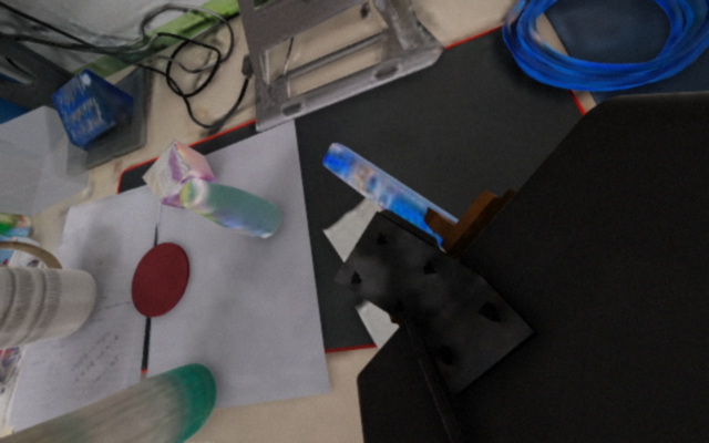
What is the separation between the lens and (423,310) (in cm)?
6.8

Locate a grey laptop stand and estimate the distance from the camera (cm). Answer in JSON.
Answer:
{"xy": [274, 24], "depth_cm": 26.9}

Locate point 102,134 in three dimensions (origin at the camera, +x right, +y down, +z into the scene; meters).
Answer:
(-0.407, -0.140, 0.351)

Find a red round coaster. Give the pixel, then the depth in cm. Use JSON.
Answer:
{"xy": [150, 280], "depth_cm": 26.7}

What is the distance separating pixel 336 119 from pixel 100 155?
0.419 metres

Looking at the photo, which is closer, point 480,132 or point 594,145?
point 594,145

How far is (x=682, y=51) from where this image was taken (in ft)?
0.550

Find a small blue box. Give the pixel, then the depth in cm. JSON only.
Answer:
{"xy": [91, 100], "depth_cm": 33.3}

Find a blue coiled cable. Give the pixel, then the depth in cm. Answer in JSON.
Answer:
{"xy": [566, 73], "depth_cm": 19.1}

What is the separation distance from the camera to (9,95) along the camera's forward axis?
0.347 metres

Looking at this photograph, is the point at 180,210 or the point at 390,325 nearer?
the point at 390,325

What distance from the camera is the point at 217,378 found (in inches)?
8.63

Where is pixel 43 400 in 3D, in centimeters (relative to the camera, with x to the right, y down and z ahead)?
(-39.1, 22.5, 27.3)

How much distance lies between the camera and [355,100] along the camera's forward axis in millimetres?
260

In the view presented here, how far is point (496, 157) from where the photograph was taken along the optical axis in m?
0.201

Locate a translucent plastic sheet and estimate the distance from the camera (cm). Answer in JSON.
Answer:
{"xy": [37, 181], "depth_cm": 33.8}

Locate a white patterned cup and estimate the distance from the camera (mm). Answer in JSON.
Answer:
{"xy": [50, 297], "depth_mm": 249}

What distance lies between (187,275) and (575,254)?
0.326m

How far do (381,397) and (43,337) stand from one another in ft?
1.362

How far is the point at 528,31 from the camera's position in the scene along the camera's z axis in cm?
20.9

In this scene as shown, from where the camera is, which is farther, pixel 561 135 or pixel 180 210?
pixel 180 210

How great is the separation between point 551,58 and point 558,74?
0.018 metres

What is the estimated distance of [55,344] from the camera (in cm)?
29.0
